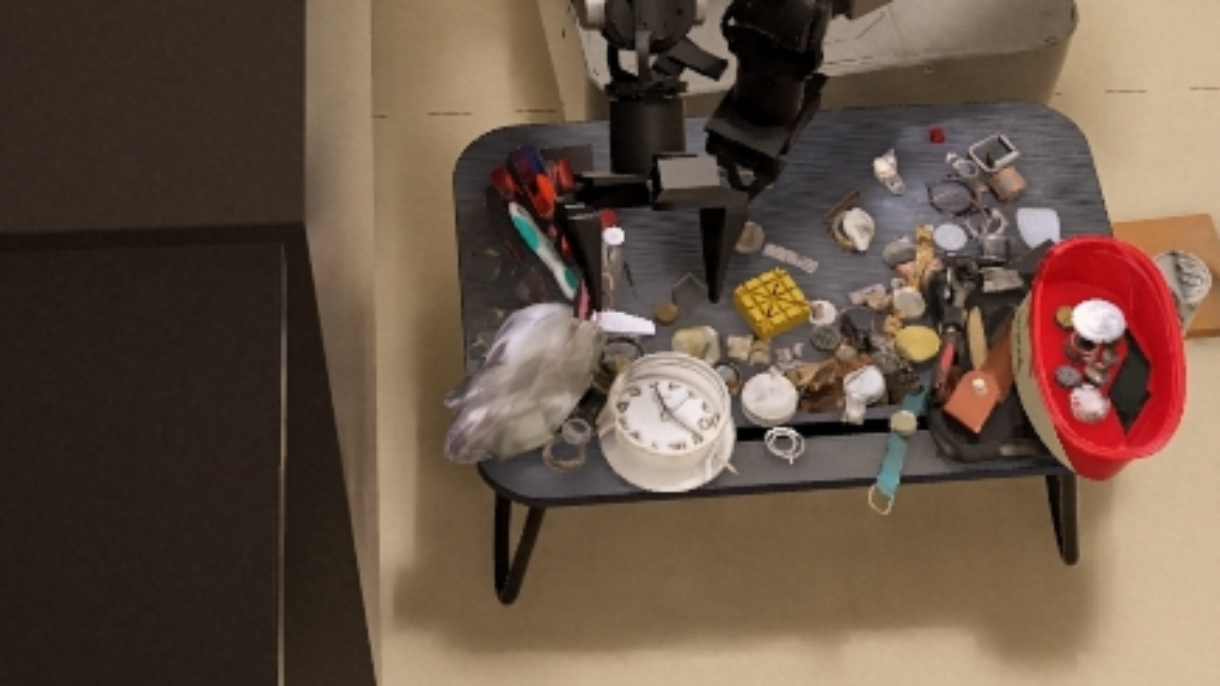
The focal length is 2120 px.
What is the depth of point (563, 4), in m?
2.129
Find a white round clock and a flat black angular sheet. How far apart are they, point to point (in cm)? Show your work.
White round clock: at (670, 442), depth ≈ 176.2 cm
Flat black angular sheet: at (1134, 383), depth ≈ 183.2 cm
Offset in the image plane ≈ 40.6 cm
Depth offset = 183.2 - 176.2 = 7.0 cm
Distance = √(offset in the image plane² + depth offset²) = √(40.6² + 7.0²) = 41.2 cm
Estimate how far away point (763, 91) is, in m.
1.703
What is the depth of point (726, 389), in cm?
177.9
